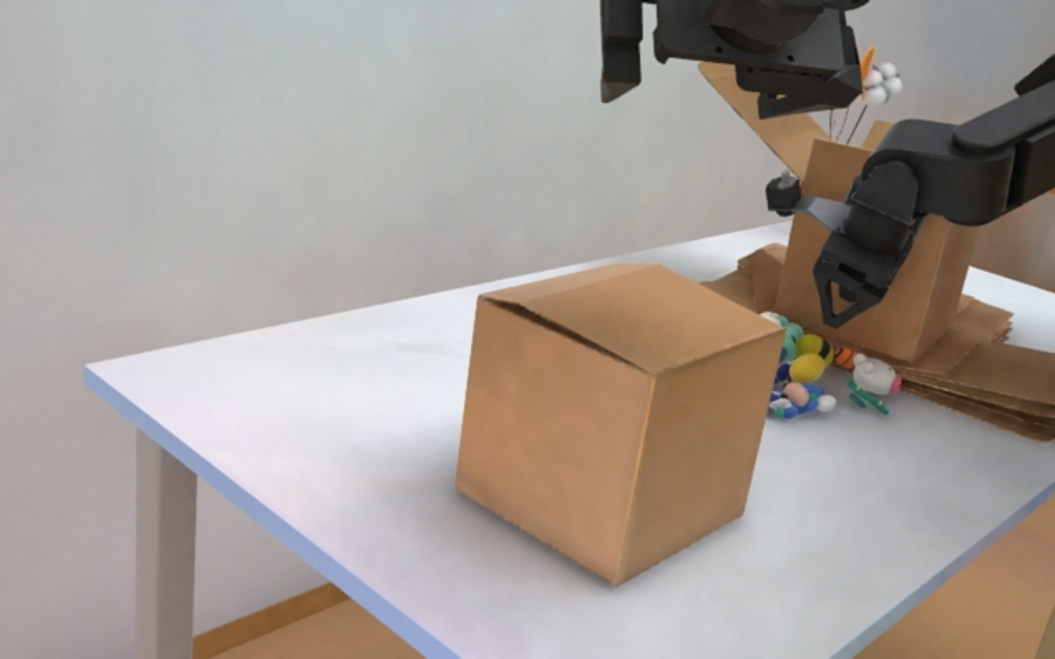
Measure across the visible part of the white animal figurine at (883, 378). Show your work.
True size ≈ 4.5 cm
Endpoints: (854, 368), (899, 385)
Size in the image = √((899 − 854)² + (385 − 368)²) = 48 px
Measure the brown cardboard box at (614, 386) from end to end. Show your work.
True size ≈ 22.3 cm
Endpoints: (574, 561), (643, 263)
Size in the image = √((643 − 574)² + (561 − 263)²) = 306 px
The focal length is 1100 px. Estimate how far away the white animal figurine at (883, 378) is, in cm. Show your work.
Distance from the camera = focal length × true size ÷ size in the image = 1100 × 4.5 ÷ 48 = 103.1 cm
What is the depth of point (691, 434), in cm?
71.6
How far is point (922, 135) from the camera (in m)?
0.926
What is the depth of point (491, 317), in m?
0.740
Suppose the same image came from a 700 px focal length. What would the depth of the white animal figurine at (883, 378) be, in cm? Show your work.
Distance from the camera = focal length × true size ÷ size in the image = 700 × 4.5 ÷ 48 = 65.6 cm
